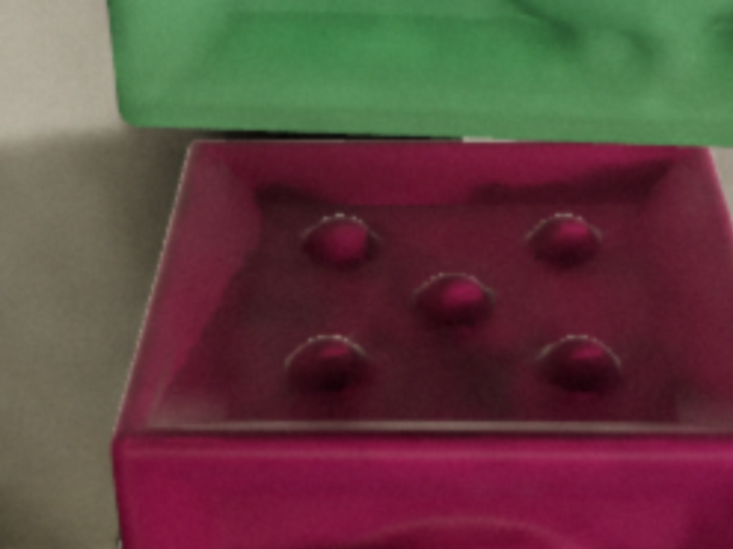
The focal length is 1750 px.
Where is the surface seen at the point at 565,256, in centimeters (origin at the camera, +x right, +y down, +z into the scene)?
(1.9, -0.2, 16.7)

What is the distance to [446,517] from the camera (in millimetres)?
145

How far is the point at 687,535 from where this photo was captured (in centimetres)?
14.4

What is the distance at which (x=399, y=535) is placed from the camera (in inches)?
5.75

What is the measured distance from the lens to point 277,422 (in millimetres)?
145

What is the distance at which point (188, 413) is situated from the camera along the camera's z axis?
0.474 feet

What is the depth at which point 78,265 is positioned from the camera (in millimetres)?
198

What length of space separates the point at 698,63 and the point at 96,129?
0.083 metres

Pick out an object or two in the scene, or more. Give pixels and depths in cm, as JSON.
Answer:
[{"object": "pink block", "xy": [535, 503], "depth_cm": 14.4}]

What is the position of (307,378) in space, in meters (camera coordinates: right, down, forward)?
(-0.005, 0.009, 0.150)

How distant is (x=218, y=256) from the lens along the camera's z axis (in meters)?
0.166

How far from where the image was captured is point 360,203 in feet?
0.585
